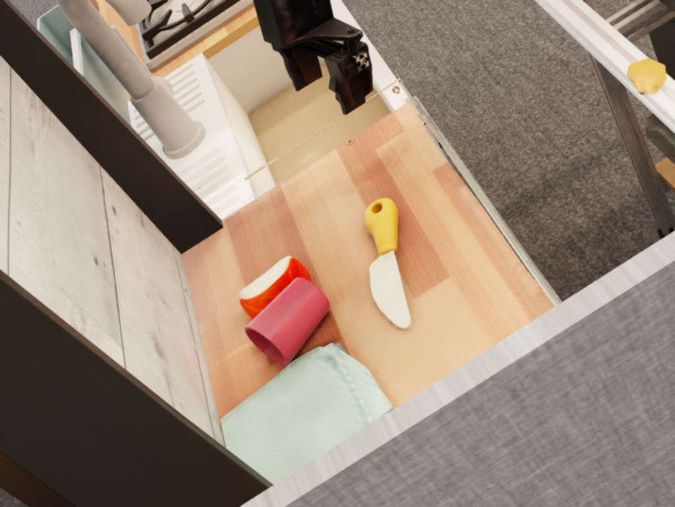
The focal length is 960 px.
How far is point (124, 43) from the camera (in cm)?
97.1
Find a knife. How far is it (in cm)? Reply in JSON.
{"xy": [391, 302], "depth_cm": 68.5}
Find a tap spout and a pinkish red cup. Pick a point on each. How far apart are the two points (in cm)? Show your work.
Tap spout: pixel (103, 37), depth ≈ 88.8 cm
Pinkish red cup: pixel (283, 342), depth ≈ 67.8 cm
Offset across the image ≈ 31.8 cm
Depth offset = 88.8 - 67.8 = 21.0 cm
Distance = √(offset across the image² + depth offset²) = √(31.8² + 21.0²) = 38.1 cm
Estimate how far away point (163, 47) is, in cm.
112.5
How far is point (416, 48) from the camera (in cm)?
188.3
